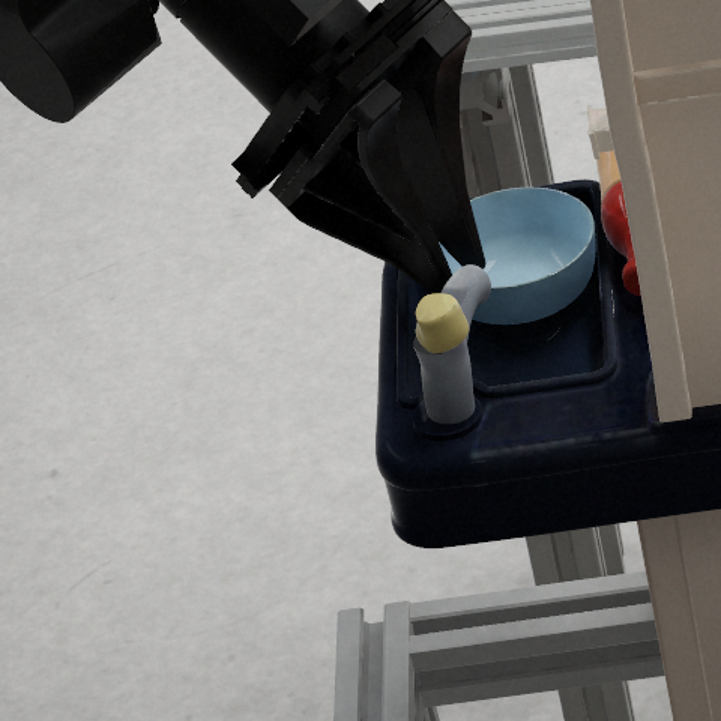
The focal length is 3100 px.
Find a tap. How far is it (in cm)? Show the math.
Location: (448, 356)
Endpoints: (436, 422), (457, 270)
Size in pixels = √((457 - 436)² + (422 - 270)²) = 153 px
True size ≈ 6.3 cm
Distance from the camera = focal length · true size / size in pixels = 3100 · 6.3 / 153 = 127.6 cm
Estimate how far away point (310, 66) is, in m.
1.194
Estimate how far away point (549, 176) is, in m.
1.736
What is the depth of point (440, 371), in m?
1.206
